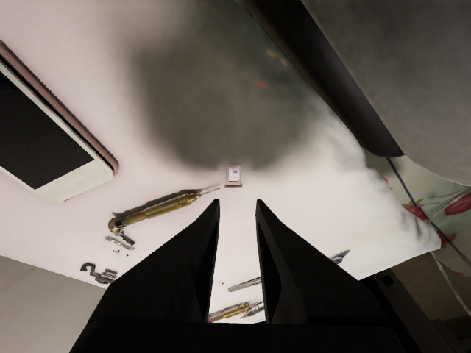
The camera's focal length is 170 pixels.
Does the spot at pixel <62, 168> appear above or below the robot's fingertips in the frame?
above
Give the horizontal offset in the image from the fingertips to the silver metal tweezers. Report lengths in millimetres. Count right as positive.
+7
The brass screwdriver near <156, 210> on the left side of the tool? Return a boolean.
true
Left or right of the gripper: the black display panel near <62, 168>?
left
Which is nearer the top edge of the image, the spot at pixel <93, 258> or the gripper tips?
the gripper tips
